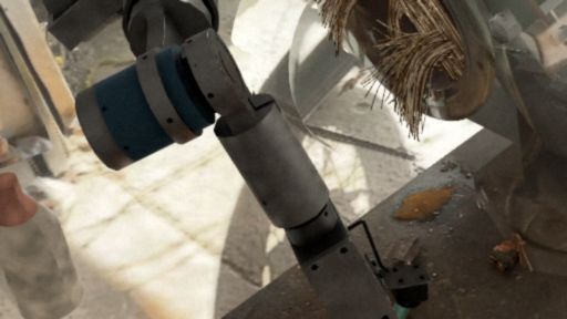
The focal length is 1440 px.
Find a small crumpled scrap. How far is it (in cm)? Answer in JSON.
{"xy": [507, 250], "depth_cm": 129.5}
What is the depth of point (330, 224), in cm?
101.1
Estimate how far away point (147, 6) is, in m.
1.027
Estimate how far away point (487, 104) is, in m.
1.333
